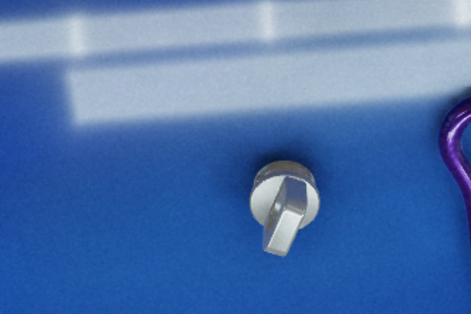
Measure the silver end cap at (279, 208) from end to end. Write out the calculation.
Real span ≈ 1.1 cm
Edges: (254, 217), (319, 195)
Span in the image = √((319 - 254)² + (217 - 195)²) = 69 px
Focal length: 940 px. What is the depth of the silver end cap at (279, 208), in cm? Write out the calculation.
Depth = focal length × real span / span in the image = 940 × 1.1 / 69 = 15.0 cm
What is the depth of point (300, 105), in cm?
14.6
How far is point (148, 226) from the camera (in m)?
0.156
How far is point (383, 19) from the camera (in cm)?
14.0
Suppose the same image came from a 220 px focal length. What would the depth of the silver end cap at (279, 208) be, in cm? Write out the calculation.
Depth = focal length × real span / span in the image = 220 × 1.1 / 69 = 3.5 cm
